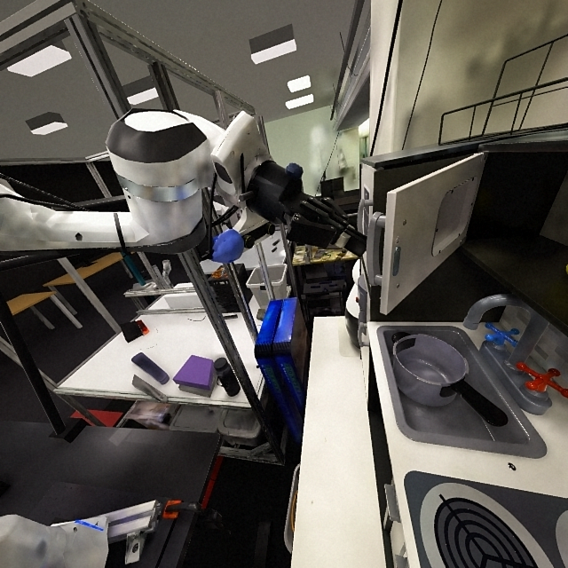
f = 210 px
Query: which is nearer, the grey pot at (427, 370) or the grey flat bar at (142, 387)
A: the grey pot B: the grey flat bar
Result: A
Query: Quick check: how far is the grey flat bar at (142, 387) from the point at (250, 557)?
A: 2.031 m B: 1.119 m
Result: B
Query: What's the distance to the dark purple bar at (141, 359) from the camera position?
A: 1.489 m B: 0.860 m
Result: A
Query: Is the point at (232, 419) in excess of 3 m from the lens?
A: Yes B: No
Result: B
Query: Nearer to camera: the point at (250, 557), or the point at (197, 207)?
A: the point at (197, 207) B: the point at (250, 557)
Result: A
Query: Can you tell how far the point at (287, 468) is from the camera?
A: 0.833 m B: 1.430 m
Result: B
